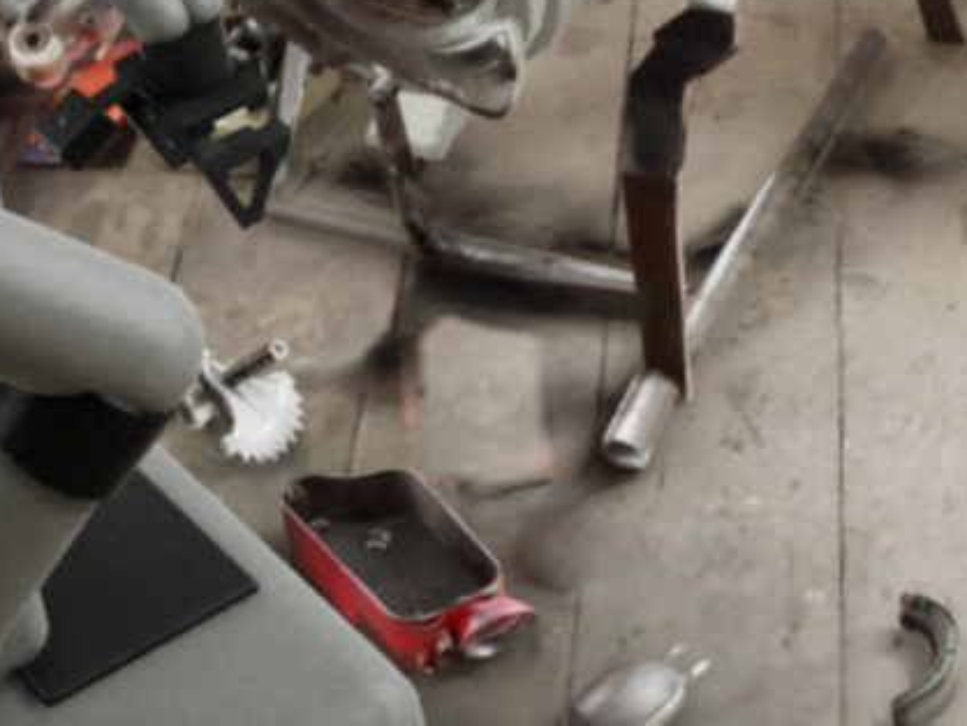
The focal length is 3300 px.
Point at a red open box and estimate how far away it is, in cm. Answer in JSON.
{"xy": [426, 613], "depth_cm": 226.8}
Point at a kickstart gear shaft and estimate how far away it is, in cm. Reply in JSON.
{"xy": [264, 433], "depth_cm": 241.6}
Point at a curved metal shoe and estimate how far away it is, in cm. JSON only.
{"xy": [935, 699], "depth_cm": 215.6}
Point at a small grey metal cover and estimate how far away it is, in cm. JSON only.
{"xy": [653, 683], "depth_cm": 216.8}
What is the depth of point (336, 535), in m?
2.346
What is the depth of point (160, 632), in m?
1.994
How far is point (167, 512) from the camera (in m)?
2.083
